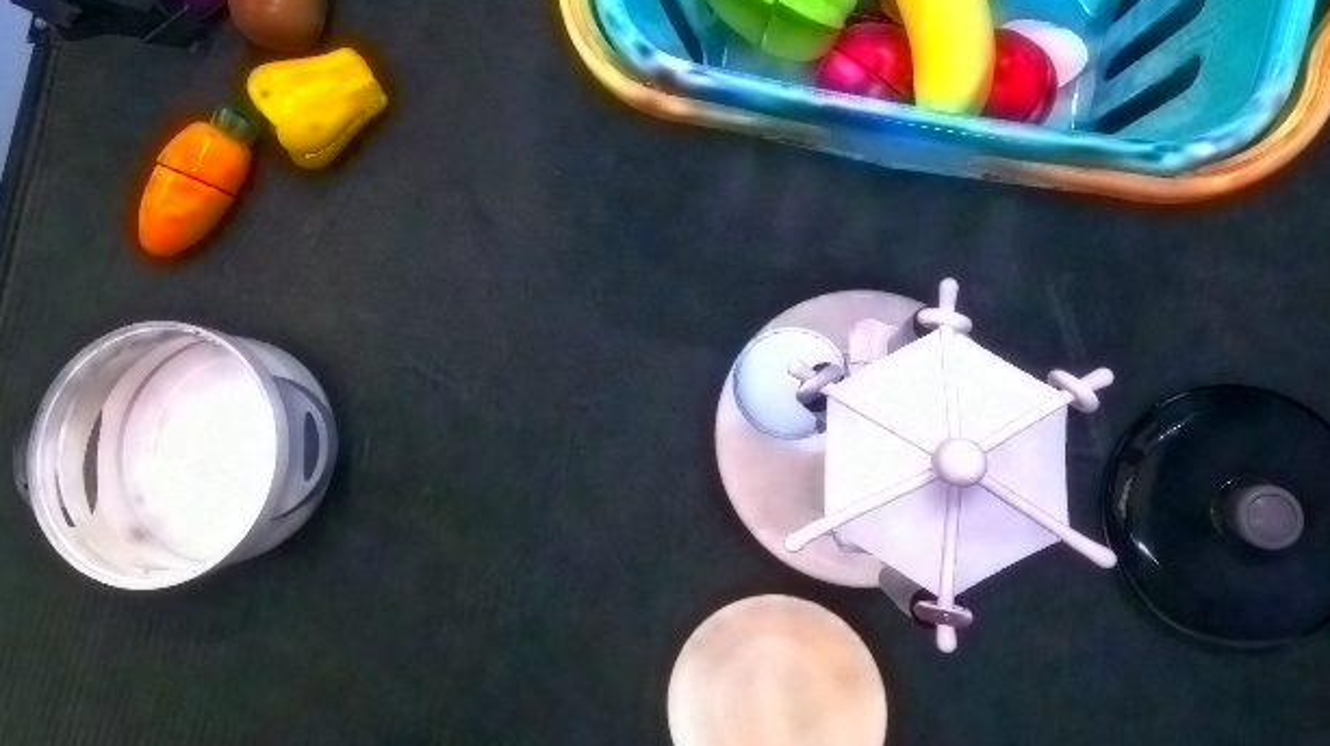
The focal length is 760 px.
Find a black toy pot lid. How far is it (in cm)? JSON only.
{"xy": [1233, 502], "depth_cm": 32.7}
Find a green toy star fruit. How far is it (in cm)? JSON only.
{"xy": [816, 18], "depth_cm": 32.3}
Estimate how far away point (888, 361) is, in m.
0.182
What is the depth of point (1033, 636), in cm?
35.3
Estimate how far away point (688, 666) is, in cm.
35.4
